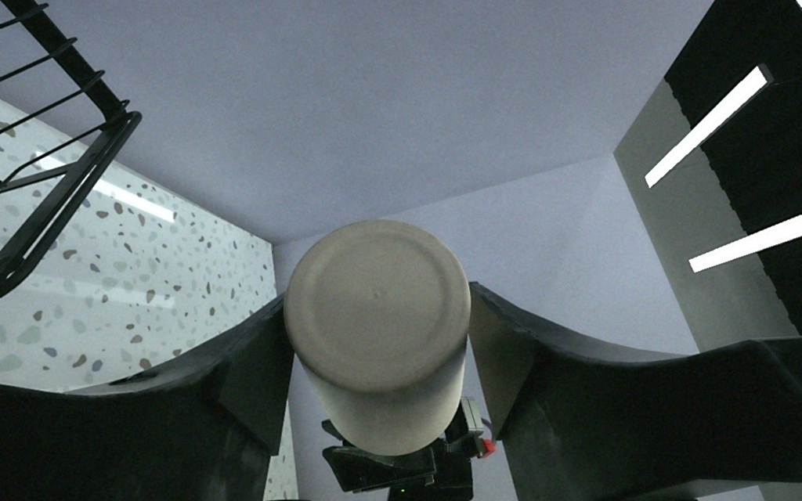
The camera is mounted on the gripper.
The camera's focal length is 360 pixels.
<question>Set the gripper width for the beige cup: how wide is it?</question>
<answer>0.056 m.</answer>
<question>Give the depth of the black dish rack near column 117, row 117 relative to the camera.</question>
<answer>0.264 m.</answer>
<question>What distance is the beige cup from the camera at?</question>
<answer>0.114 m.</answer>
